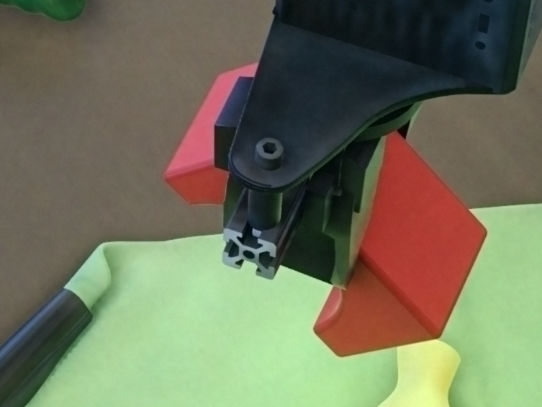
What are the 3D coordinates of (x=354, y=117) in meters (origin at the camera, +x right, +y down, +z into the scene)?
(0.015, -0.015, 0.475)

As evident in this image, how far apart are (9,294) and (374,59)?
0.176 m

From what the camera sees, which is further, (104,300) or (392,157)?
(104,300)

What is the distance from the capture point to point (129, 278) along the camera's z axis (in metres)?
0.634

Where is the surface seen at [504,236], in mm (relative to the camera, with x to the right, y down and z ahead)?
(57, 8, 650)

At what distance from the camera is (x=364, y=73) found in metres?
0.481

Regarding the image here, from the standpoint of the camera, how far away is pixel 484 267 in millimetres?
646

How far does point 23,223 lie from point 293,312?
68mm

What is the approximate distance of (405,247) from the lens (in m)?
0.538

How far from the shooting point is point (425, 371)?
0.614 metres

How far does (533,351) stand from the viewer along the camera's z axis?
2.093 feet

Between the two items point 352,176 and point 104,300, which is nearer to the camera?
point 352,176

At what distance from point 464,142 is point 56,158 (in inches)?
3.97

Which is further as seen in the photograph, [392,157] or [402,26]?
[392,157]

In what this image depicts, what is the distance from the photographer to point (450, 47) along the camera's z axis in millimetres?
476

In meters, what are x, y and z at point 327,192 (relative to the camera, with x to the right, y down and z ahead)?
(0.010, -0.002, 0.488)

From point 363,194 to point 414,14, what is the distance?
0.038 metres

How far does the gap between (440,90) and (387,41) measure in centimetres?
1.3

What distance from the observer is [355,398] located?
628mm

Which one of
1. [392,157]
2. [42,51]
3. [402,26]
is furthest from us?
[42,51]

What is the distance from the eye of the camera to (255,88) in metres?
0.478

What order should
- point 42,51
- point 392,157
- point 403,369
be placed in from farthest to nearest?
point 42,51 > point 403,369 > point 392,157
